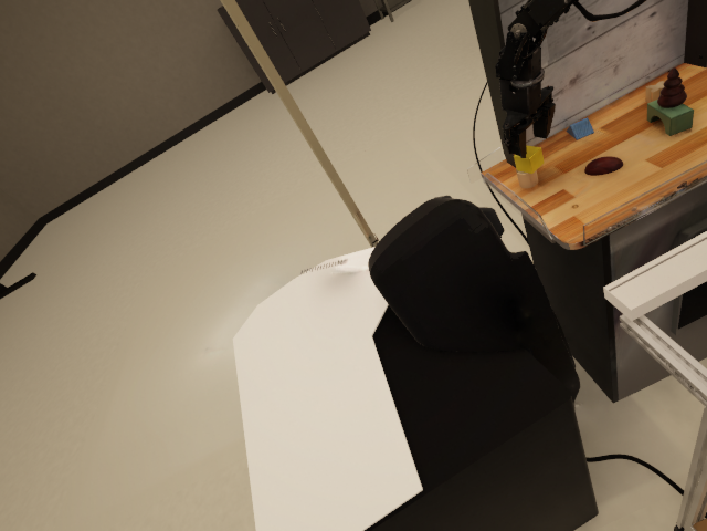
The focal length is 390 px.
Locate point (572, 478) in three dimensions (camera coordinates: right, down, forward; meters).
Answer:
(0.327, 0.317, 0.562)

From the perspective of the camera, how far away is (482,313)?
48.1 cm

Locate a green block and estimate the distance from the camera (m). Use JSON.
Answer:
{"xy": [683, 121], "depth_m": 0.528}

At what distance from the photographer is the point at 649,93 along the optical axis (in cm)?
60.6

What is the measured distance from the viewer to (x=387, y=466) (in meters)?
0.468

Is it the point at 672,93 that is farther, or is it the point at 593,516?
the point at 593,516

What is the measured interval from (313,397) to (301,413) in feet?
0.091

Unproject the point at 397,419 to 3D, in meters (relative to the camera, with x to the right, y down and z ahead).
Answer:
(0.058, 0.201, 0.503)

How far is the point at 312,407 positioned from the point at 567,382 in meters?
0.359

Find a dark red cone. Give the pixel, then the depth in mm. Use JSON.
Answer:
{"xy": [668, 92], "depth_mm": 529}

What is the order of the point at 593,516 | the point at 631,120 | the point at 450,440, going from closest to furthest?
the point at 450,440
the point at 631,120
the point at 593,516

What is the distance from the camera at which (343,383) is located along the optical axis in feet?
1.916

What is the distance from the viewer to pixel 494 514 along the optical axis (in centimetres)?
53.3

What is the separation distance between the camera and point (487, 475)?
45.7 centimetres

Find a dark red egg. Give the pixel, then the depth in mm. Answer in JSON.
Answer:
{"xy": [602, 168], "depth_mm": 554}

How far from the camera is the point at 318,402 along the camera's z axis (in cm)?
58.2

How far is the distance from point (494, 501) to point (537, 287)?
29.5 cm

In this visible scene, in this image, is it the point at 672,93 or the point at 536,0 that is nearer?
the point at 536,0

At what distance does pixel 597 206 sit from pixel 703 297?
315 millimetres

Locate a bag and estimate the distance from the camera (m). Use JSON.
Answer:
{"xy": [460, 267], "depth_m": 0.468}

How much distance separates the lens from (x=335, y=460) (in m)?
0.505
